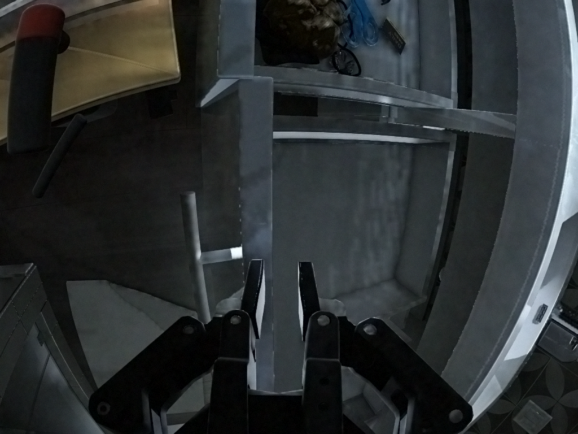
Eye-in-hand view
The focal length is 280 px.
<question>Can you tell if the spot at pixel (269, 225) is more than 3 inches away from the camera?</question>
<answer>yep</answer>
<question>Estimate the distance between the camera and the blue scissors at (363, 20). Tell me briefly.</question>
<answer>Around 12.3 inches.</answer>
<question>depth from camera for the spot at pixel (294, 71)
Tell me briefly.</question>
<answer>It's 9.7 inches away.</answer>
